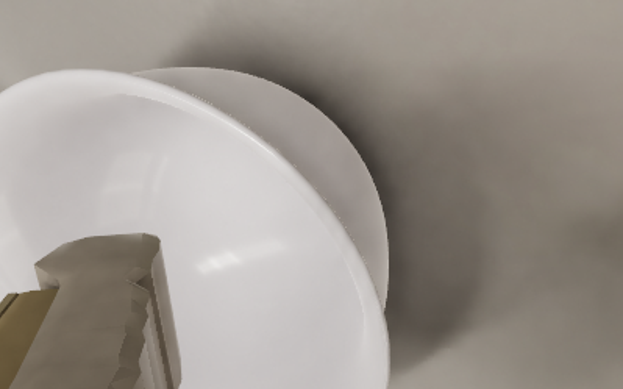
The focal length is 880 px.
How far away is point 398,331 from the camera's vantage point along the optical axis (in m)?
0.287

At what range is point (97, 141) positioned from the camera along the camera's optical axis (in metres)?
0.255

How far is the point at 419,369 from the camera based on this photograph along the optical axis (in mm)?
292

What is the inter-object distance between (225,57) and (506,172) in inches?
3.48

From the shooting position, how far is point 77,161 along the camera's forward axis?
0.256 meters

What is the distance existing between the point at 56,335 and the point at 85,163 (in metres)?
0.162

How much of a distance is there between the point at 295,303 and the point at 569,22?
0.392 ft

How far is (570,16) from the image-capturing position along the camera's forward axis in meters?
0.208

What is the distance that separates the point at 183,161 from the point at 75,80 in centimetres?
7.5

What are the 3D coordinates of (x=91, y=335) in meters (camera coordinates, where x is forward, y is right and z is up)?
(0.101, -0.024, -0.015)

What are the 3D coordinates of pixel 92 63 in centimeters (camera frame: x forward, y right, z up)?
(28.6, -6.8, 4.1)

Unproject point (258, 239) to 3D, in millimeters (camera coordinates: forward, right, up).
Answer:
(279, -16, -14)

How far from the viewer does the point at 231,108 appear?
204 mm

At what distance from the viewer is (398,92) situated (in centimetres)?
24.1

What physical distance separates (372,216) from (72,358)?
0.128 m

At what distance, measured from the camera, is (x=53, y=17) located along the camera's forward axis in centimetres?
28.3

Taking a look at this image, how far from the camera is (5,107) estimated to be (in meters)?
0.215

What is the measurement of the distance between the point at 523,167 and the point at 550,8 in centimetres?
4.6
